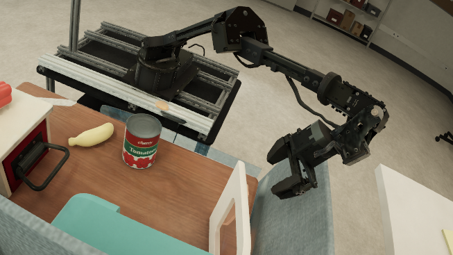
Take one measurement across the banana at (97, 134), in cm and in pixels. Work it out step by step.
Real size ≈ 9.2 cm
Opposite edges: (69, 145), (113, 128)
Size in pixels = √((113 − 69)² + (145 − 128)²) = 47 px
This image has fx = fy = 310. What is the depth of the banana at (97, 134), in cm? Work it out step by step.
Depth = focal length × real size / size in pixels = 310 × 9.2 / 47 = 60.7 cm
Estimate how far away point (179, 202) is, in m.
0.53
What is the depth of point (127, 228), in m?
0.31
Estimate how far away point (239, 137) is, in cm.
177.3
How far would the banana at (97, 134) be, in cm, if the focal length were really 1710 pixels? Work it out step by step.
Depth = focal length × real size / size in pixels = 1710 × 9.2 / 47 = 334.7 cm
